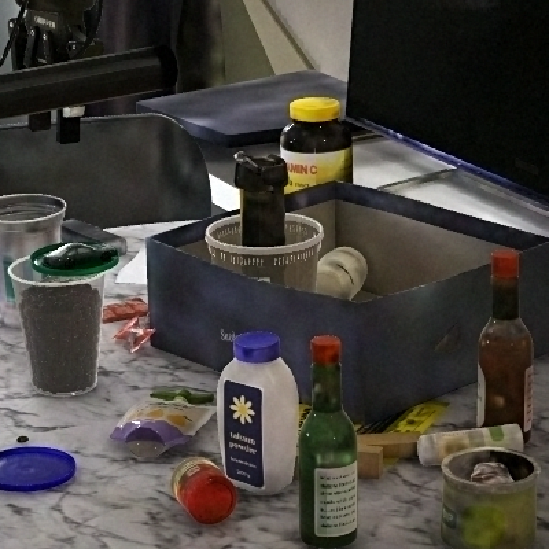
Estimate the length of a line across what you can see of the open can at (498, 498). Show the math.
Actual span: about 7.6 cm
Edge pixels: (441, 497), (536, 499)
Span in pixels = sqrt((536 - 441)^2 + (499 - 497)^2) = 95 px
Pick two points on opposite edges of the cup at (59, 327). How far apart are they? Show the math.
Actual span: about 7.8 cm
Edge pixels: (20, 324), (101, 331)
Span in pixels = sqrt((101 - 20)^2 + (331 - 324)^2) = 81 px
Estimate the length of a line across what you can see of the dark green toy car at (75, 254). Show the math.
Actual span: about 7.2 cm
Edge pixels: (41, 263), (110, 246)
Span in pixels = sqrt((110 - 41)^2 + (263 - 246)^2) = 71 px
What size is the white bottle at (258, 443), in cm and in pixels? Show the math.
Actual span: about 11.7 cm
Edge pixels: (258, 364), (258, 493)
Span in pixels = 493 - 364 = 129 px
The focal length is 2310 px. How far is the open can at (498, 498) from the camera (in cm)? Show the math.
Distance = focal length * actual span / span in pixels = 2310 * 7.6 / 95 = 184.8 cm
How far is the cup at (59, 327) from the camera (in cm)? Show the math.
Distance = focal length * actual span / span in pixels = 2310 * 7.8 / 81 = 222.4 cm
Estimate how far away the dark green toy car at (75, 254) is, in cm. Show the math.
Distance = focal length * actual span / span in pixels = 2310 * 7.2 / 71 = 234.3 cm
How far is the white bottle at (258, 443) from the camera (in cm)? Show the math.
Distance = focal length * actual span / span in pixels = 2310 * 11.7 / 129 = 209.5 cm
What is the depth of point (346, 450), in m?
1.875
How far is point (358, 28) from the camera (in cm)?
346.3
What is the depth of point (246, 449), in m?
2.007
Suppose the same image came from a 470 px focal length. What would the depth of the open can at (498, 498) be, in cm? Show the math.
Distance = focal length * actual span / span in pixels = 470 * 7.6 / 95 = 37.6 cm
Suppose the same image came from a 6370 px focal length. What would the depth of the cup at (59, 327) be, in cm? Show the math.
Distance = focal length * actual span / span in pixels = 6370 * 7.8 / 81 = 613.4 cm
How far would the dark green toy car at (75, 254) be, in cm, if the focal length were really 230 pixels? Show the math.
Distance = focal length * actual span / span in pixels = 230 * 7.2 / 71 = 23.3 cm
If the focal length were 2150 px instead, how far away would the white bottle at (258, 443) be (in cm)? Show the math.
Distance = focal length * actual span / span in pixels = 2150 * 11.7 / 129 = 195.0 cm
